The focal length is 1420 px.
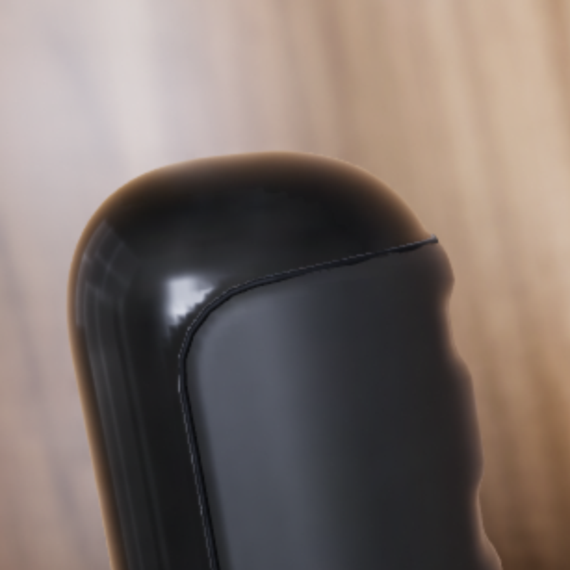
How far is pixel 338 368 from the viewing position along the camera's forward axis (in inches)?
2.46

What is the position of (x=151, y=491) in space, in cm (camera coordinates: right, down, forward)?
(-0.6, 0.9, 6.3)

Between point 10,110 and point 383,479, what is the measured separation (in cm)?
10.8

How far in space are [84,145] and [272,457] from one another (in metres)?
0.10

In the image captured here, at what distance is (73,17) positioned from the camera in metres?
0.16

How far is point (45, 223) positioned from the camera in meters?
0.16

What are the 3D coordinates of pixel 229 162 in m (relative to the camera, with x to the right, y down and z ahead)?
(-0.003, -0.006, 0.068)

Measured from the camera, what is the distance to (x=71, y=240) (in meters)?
0.16

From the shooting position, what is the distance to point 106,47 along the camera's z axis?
161 mm

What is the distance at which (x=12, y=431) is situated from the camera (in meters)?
0.16

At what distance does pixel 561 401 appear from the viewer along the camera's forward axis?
0.16m

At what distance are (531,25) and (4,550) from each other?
0.08 m

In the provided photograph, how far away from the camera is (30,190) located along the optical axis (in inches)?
6.33

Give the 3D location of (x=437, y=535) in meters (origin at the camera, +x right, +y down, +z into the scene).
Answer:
(0.007, 0.011, 0.064)

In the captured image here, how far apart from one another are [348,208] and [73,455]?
0.10m

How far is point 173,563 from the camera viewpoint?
0.06 metres

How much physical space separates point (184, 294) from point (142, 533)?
0.01 metres
